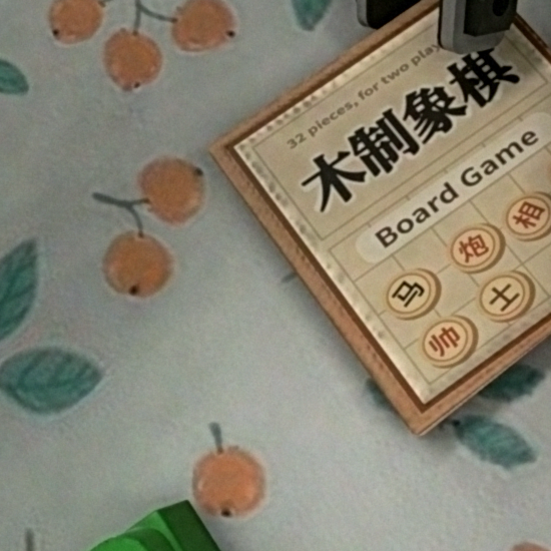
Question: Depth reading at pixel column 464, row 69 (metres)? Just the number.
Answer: 0.254

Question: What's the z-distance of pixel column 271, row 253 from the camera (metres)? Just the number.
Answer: 0.272

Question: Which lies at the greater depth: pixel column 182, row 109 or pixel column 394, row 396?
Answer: pixel column 182, row 109

